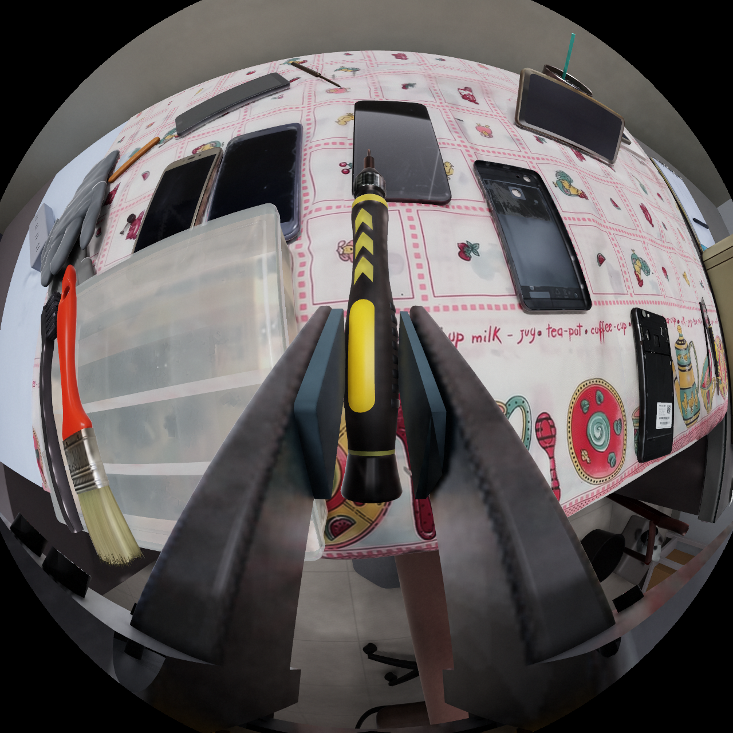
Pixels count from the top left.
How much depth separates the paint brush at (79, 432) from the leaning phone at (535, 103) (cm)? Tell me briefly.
Roughly 8.0cm farther from the camera.
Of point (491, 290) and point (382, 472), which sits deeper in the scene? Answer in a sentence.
I'd go with point (491, 290).
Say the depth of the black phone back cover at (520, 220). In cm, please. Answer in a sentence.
Its depth is about 18.5cm.
